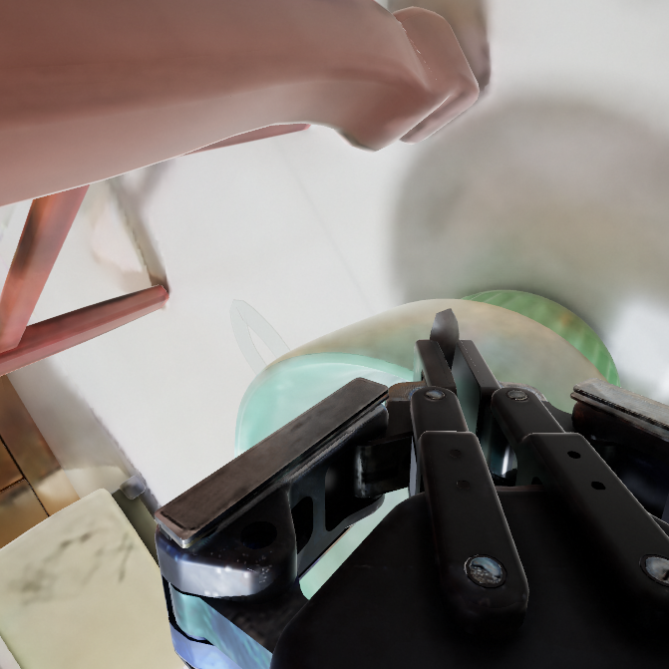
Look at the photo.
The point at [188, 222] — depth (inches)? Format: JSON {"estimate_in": 25.9}
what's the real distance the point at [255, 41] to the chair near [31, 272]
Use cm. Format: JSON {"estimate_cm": 33.0}
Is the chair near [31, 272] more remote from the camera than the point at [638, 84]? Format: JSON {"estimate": true}
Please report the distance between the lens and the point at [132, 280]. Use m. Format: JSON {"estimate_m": 0.795}
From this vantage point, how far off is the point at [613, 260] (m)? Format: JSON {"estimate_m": 0.371}
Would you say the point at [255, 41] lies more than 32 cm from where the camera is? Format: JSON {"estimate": false}
